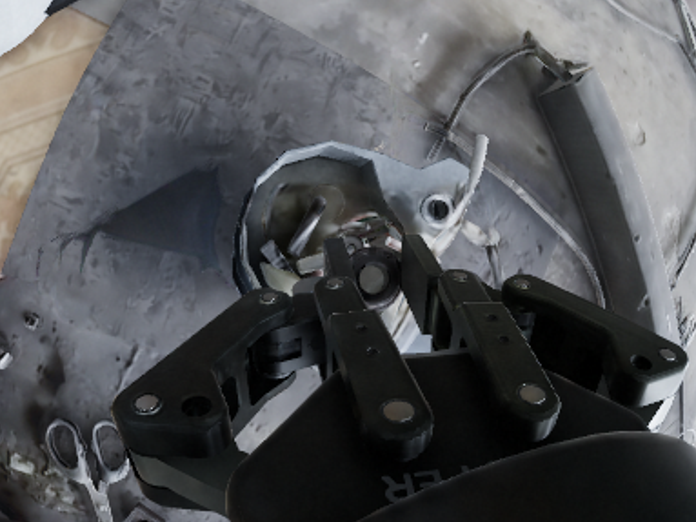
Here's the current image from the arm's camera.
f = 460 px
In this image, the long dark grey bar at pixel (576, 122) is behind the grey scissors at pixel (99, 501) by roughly 4.6 cm.
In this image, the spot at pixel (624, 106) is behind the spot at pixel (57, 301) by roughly 11.2 cm.
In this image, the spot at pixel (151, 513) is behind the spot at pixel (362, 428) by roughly 21.2 cm.
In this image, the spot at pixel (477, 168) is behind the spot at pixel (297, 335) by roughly 14.2 cm.
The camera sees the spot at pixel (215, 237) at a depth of 29.1 cm.
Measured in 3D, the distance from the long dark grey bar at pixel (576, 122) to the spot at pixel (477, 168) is 13.2 cm.
